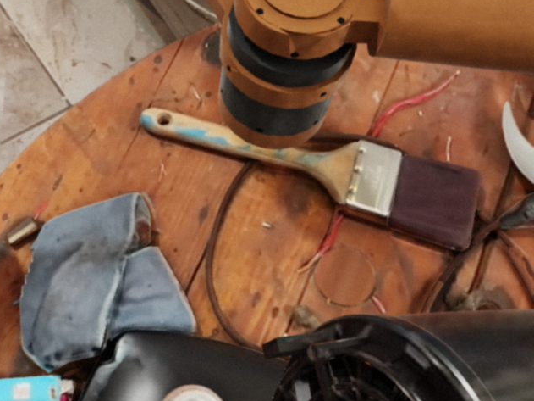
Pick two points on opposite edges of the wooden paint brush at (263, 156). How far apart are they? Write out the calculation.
True size ≈ 28.5 cm
Edges: (141, 124), (474, 212)
Size in the image = √((474 - 141)² + (212 - 124)²) = 344 px
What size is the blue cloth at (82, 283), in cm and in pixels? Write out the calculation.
True size ≈ 11.2 cm
Edges: (19, 301), (166, 261)
Size in the image = √((166 - 19)² + (301 - 261)²) = 152 px
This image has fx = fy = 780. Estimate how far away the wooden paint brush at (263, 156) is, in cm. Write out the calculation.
Depth = focal length · true size / size in the image = 780 · 28.5 / 344 = 64.6 cm
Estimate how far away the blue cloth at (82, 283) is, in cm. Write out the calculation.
Depth = focal length · true size / size in the image = 780 · 11.2 / 152 = 57.5 cm
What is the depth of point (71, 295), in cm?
54.7
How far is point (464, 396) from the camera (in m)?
0.22
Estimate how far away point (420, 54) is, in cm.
37.8
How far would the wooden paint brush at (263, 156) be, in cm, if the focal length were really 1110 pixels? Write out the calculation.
Depth = focal length · true size / size in the image = 1110 · 28.5 / 344 = 92.0 cm
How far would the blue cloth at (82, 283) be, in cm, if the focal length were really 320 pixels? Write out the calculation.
Depth = focal length · true size / size in the image = 320 · 11.2 / 152 = 23.6 cm
